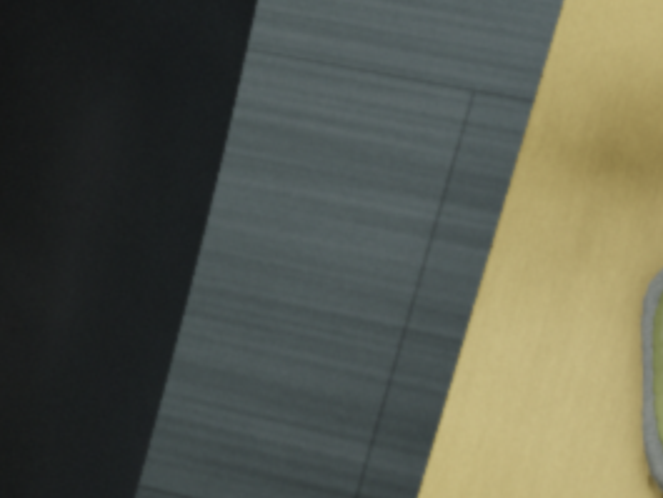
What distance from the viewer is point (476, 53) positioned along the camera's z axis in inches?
74.04

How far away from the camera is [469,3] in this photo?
1905 mm

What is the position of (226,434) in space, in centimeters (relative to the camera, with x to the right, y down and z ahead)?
(-10.6, 18.9, 178.4)

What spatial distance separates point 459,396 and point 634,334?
0.342 ft

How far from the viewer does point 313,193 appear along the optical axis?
1.861 metres

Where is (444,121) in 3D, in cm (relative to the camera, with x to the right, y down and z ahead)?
(12.2, -13.9, 185.9)

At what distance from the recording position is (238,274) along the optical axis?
184.5cm

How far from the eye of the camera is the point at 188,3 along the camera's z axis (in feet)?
5.712

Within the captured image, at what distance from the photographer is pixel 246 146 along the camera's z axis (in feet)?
6.228

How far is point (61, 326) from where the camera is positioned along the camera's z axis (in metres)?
1.512

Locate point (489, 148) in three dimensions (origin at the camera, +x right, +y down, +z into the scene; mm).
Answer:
(169, -107, 1836)

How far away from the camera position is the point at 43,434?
150.4 cm

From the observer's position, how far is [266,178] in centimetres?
187.9

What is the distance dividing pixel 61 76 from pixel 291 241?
456mm
